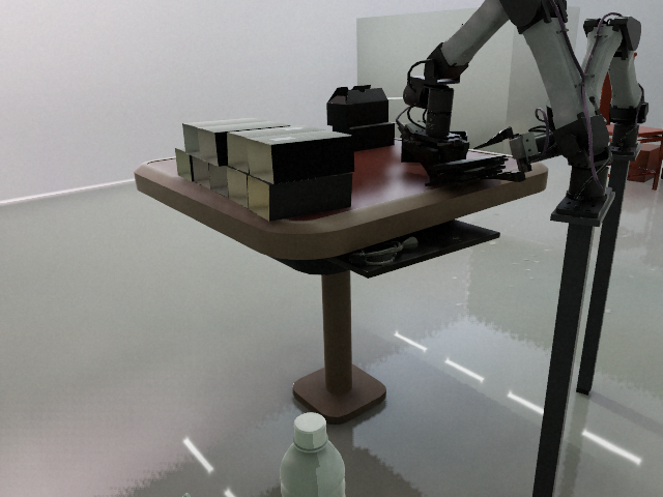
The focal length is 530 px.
Does the black carton @ x=285, y=157 lie beyond 2 metres of the camera? Yes or no?
=> No.
Is the camera more than 2 metres away from the black box @ x=341, y=106? Yes or no?
=> No.
From this vantage point, how far off is the flat black slab @ x=459, y=164? Round it. Tell me briefly.
=> From where the picture was taken, the flat black slab @ x=459, y=164 is about 1.1 metres away.
Determine the distance from point x=649, y=329 to the black box @ x=341, y=106. Round it. Tell me briefly.
=> The segment joining point x=649, y=329 and the black box @ x=341, y=106 has a length of 1.5 metres.
Could you estimate how far point x=611, y=334 is from the camera? Round it. Tell me briefly.
=> From the lens, point x=611, y=334 is about 2.1 metres away.
Please tell me the depth of point x=223, y=338 as seen from the camera. Round it. Tell me briefly.
=> Seen from the camera, point x=223, y=338 lies at a depth of 2.2 metres.
Check whether the distance from the camera to point x=95, y=299 is below 1 metre. Yes or no?
=> No.
